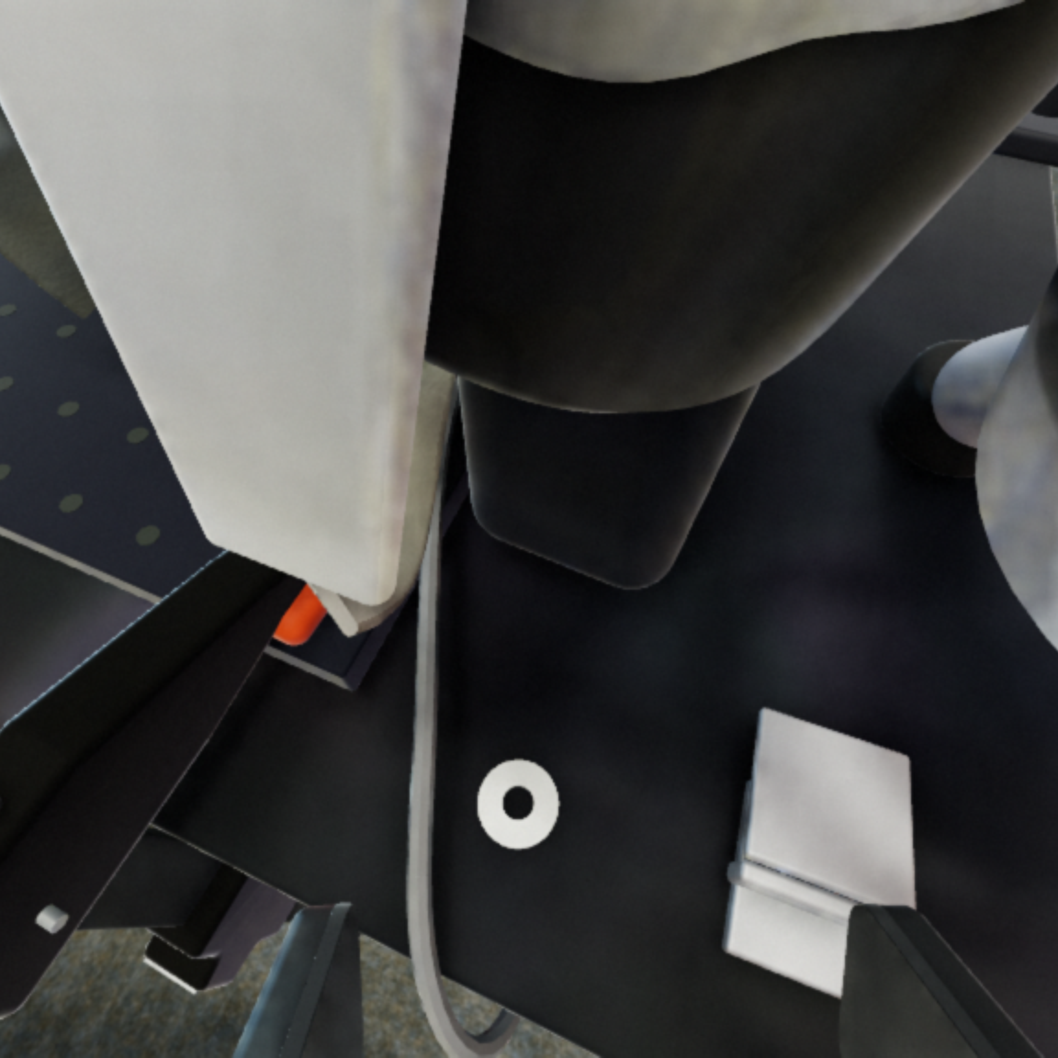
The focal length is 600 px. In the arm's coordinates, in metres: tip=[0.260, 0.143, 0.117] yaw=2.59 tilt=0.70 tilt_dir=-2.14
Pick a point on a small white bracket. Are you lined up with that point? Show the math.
Small white bracket: pixel (799, 832)
Where the gripper would land if lowered straight down: (564, 923)
Gap right in the picture ≈ 0.047 m
Gap up in the picture ≈ 0.015 m
Picture right, in the arm's axes = (cos(yaw), sin(yaw)) = (cos(2.59), sin(2.59)) = (-0.852, 0.524)
Picture up, in the arm's axes = (-sin(yaw), cos(yaw)) = (-0.524, -0.852)
Move = gap right · picture right + gap up · picture up = 0.047 · (-0.852, 0.524) + 0.015 · (-0.524, -0.852) = (-0.048, 0.012) m
New position = tip + move = (0.260, 0.143) + (-0.048, 0.012) = (0.212, 0.155) m
Distance to move = √((-0.048)² + 0.012²) = 0.049 m
Lined up (within 0.02 m)? 0.049 ≥ 0.02, so no
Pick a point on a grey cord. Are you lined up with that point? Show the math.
Grey cord: pixel (417, 844)
Where the gripper would land if lowered straight down: (564, 923)
Gap right in the picture ≈ -0.029 m
Gap up in the picture ≈ 0.014 m
Picture right, in the arm's axes = (cos(yaw), sin(yaw)) = (cos(2.59), sin(2.59)) = (-0.852, 0.524)
Picture up, in the arm's axes = (-sin(yaw), cos(yaw)) = (-0.524, -0.852)
Move = gap right · picture right + gap up · picture up = -0.029 · (-0.852, 0.524) + 0.014 · (-0.524, -0.852) = (0.017, -0.027) m
New position = tip + move = (0.260, 0.143) + (0.017, -0.027) = (0.277, 0.116) m
Distance to move = √(0.017² + (-0.027)²) = 0.032 m
Lined up (within 0.02 m)? 0.032 ≥ 0.02, so no
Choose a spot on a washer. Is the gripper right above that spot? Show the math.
Washer: pixel (531, 776)
Where the gripper would land if lowered straight down: (564, 923)
Gap right in the picture ≈ -0.006 m
Gap up in the picture ≈ 0.028 m
Picture right, in the arm's axes = (cos(yaw), sin(yaw)) = (cos(2.59), sin(2.59)) = (-0.852, 0.524)
Picture up, in the arm's axes = (-sin(yaw), cos(yaw)) = (-0.524, -0.852)
Move = gap right · picture right + gap up · picture up = -0.006 · (-0.852, 0.524) + 0.028 · (-0.524, -0.852) = (-0.010, -0.027) m
New position = tip + move = (0.260, 0.143) + (-0.010, -0.027) = (0.250, 0.116) m
Distance to move = √((-0.010)² + (-0.027)²) = 0.029 m
Lined up (within 0.02 m)? 0.029 ≥ 0.02, so no
